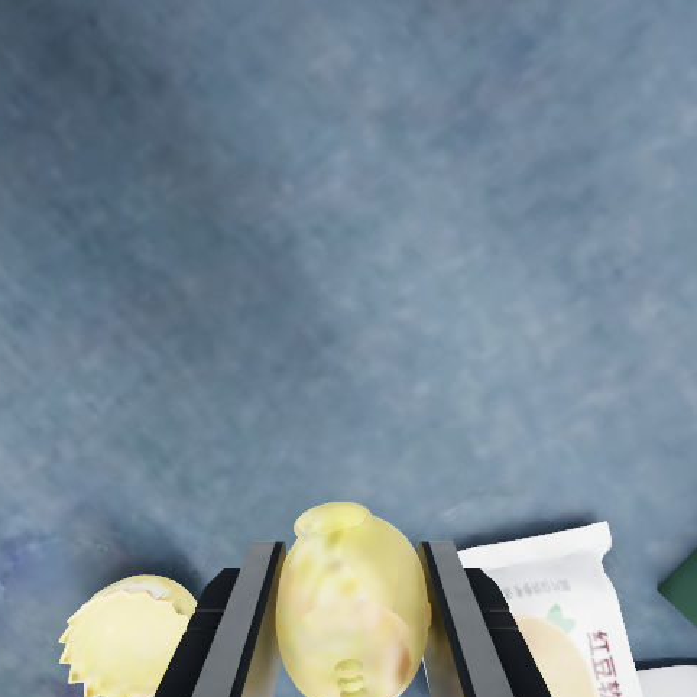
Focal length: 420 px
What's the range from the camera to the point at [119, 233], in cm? About 14.1 cm.
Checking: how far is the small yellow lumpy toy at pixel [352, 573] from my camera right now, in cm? About 7.4 cm.
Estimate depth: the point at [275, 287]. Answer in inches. About 5.7 in.
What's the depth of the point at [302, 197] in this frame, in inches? About 5.5 in.
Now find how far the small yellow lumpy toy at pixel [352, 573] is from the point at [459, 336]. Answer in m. About 0.093 m.
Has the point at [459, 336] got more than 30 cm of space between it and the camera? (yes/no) No.
